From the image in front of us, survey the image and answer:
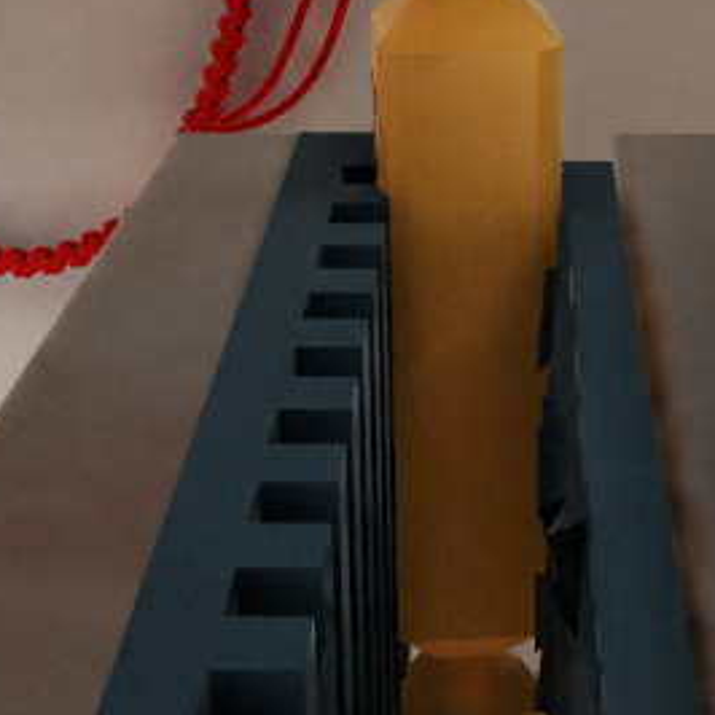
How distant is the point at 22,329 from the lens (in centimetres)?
25.8

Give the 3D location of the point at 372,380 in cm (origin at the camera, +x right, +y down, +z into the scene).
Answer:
(0.0, 0.1, 5.9)

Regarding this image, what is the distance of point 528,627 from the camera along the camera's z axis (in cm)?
7.3

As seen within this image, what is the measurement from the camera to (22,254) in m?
0.248

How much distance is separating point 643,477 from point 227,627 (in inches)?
0.50

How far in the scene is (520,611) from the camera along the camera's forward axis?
0.072 m

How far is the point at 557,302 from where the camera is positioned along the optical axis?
0.061 metres

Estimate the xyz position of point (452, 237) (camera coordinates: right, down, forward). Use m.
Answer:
(0.003, -0.004, 0.066)

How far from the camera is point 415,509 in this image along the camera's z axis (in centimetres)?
7.0

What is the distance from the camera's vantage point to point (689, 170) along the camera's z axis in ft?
0.221

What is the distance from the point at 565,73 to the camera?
236 millimetres

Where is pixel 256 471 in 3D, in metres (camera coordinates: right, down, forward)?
(-0.002, 0.003, 0.047)

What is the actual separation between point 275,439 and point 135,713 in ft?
0.042

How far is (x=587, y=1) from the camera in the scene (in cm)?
23.2
